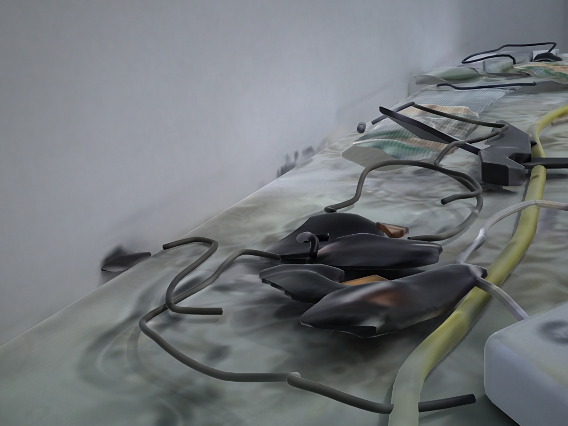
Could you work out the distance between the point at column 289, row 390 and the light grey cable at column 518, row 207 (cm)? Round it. 25 centimeters.
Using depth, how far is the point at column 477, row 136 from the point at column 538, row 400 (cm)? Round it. 54 centimeters.
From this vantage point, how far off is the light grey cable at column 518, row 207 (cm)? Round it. 48 centimeters.
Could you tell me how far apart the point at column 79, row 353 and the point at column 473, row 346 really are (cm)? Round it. 22 centimeters.
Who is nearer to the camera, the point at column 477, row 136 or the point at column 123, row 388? The point at column 123, row 388.
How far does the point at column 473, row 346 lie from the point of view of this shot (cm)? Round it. 34 centimeters.
